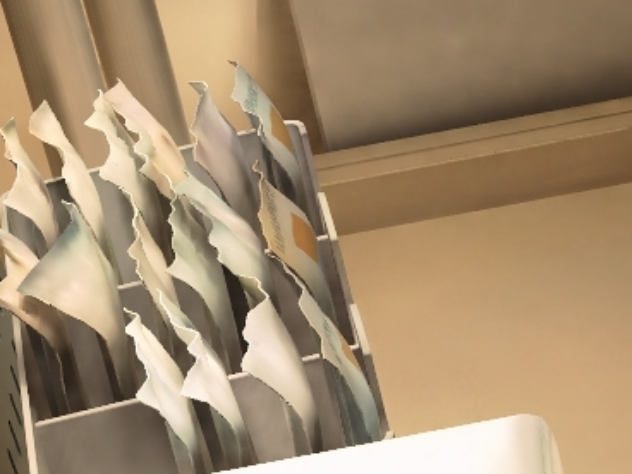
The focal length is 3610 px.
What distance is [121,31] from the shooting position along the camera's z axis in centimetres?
169.3

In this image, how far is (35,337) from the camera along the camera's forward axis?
3.350 feet

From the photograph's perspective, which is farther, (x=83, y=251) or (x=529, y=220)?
(x=529, y=220)

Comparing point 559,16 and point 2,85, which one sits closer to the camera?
point 559,16

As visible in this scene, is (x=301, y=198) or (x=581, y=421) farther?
(x=581, y=421)

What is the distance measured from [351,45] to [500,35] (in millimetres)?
69

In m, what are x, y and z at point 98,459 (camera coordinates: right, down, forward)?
(-0.058, 0.060, 0.968)

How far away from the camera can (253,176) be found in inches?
42.19

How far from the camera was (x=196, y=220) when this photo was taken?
1.024 metres

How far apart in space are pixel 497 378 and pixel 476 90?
0.642 ft

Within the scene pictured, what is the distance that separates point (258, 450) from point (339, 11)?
0.698 meters

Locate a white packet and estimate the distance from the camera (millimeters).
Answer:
(280,370), 907 millimeters

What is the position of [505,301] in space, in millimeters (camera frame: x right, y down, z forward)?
(83, 28, 1576)

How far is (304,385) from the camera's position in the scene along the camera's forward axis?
91.2 centimetres

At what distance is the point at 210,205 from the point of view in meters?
0.987

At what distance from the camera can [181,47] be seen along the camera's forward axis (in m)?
1.876

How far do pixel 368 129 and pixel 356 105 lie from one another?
0.014 metres

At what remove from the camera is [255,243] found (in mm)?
982
